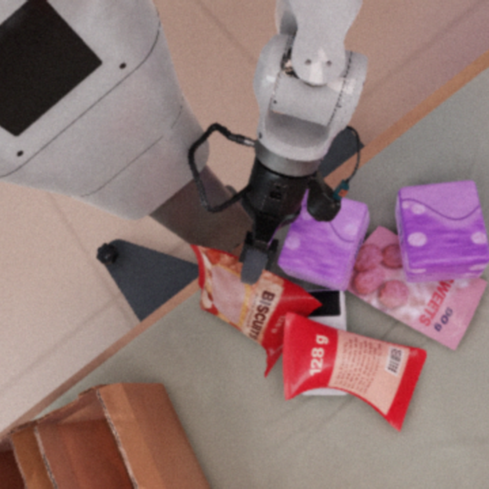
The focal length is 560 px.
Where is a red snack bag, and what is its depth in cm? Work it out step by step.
Pixel: (389, 367)
Edge pixels: (282, 354), (412, 391)
Apparent size = sqrt((412 - 282)^2 + (391 - 354)^2) = 135 px
Actual size ≈ 17.9 cm
Distance from the camera = focal length * actual size / apparent size = 560 * 17.9 / 135 = 74.3 cm
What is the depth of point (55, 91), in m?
0.420
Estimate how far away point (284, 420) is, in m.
0.799
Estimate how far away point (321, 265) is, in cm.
76.5
